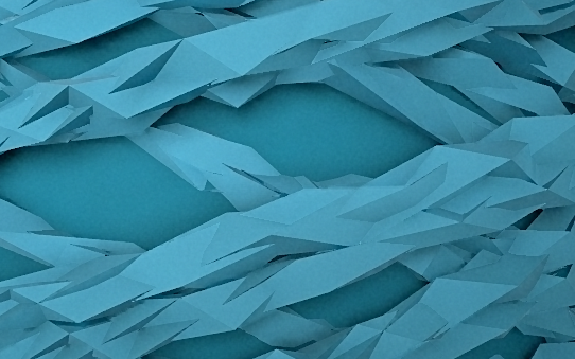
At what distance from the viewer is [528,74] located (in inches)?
2.19

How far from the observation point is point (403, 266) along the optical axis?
0.052 meters

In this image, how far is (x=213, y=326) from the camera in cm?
4.4

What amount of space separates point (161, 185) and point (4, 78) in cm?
1.4

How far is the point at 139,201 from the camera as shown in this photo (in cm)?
4.8

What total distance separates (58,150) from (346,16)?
0.022 meters

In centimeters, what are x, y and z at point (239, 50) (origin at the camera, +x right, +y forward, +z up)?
(-0.3, 4.1, 0.8)

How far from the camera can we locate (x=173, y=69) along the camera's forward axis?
0.042 meters

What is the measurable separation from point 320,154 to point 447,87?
0.011m

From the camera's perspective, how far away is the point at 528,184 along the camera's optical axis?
0.155ft

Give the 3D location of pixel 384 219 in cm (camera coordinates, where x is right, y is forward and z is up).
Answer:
(0.6, 4.6, -0.3)

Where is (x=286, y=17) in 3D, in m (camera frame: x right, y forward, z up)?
(0.000, 0.042, 0.010)

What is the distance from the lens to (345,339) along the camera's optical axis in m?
0.046

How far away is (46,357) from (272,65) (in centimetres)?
2.4

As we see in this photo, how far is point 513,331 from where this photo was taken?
0.059 metres

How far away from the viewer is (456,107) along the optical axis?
49 millimetres
